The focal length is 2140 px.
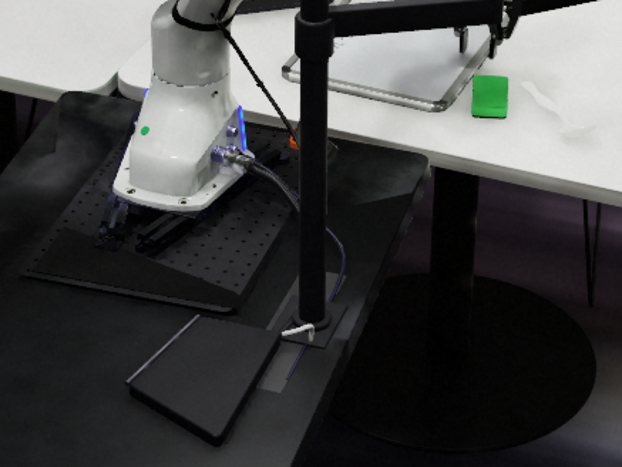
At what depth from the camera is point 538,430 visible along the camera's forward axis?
3840 millimetres

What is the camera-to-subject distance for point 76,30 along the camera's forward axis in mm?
3574

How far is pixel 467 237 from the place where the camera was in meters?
3.841

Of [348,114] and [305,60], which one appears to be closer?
[305,60]

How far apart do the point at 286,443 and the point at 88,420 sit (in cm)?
24.7

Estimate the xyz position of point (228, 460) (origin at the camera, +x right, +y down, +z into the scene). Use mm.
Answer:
(-99, 273, 2570)

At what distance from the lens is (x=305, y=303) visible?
277.3 centimetres

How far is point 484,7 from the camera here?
258.8 cm

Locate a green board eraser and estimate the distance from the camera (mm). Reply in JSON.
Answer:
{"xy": [483, 93], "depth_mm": 3358}

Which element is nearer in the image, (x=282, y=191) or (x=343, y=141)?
(x=282, y=191)

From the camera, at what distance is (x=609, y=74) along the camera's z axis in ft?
11.323

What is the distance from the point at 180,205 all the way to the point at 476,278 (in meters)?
1.402

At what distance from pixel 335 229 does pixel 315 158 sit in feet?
1.186

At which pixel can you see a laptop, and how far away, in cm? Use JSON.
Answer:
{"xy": [214, 393], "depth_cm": 265.0}

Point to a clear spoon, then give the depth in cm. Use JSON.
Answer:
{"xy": [550, 106], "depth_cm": 334.2}

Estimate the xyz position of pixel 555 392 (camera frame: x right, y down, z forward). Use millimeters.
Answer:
(449, 291, 3933)

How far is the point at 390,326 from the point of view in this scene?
161.21 inches

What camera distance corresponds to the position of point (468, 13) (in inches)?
101.90

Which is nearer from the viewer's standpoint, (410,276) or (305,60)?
(305,60)

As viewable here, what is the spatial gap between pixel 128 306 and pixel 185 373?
0.191 metres
